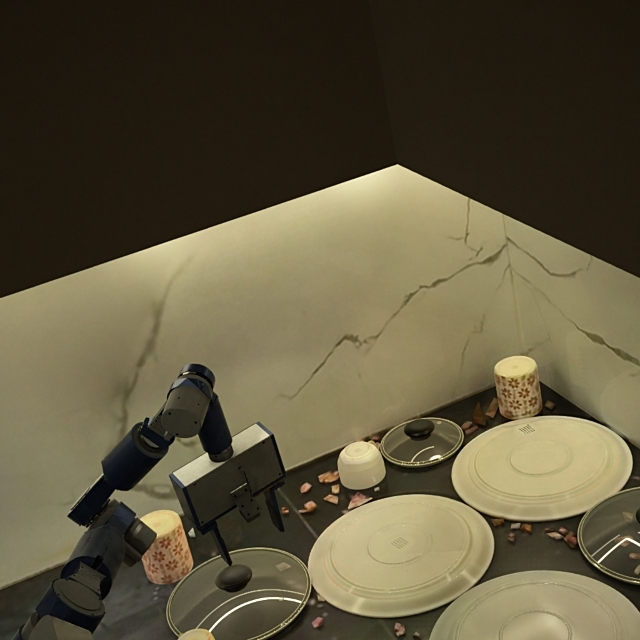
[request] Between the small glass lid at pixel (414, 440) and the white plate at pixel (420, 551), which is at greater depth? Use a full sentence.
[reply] Depth comparison of the small glass lid at pixel (414, 440) and the white plate at pixel (420, 551): the farther is the small glass lid.
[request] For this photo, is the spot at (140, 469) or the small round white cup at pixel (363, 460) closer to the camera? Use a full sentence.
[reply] Of the spot at (140, 469) and the small round white cup at pixel (363, 460), the shallower in depth is the spot at (140, 469).
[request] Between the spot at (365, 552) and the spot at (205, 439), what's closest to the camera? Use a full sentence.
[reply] Looking at the spot at (365, 552) and the spot at (205, 439), what sits nearer the lens is the spot at (205, 439).
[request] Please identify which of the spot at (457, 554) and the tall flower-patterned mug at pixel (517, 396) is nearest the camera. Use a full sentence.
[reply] The spot at (457, 554) and the tall flower-patterned mug at pixel (517, 396) differ in depth, and the closer of them is the spot at (457, 554).
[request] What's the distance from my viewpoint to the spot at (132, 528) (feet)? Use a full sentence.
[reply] From the lens, the spot at (132, 528) is about 5.3 feet away.
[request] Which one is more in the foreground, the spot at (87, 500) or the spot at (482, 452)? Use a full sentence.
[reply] When the spot at (87, 500) and the spot at (482, 452) are compared by distance to the camera, the closer is the spot at (87, 500).
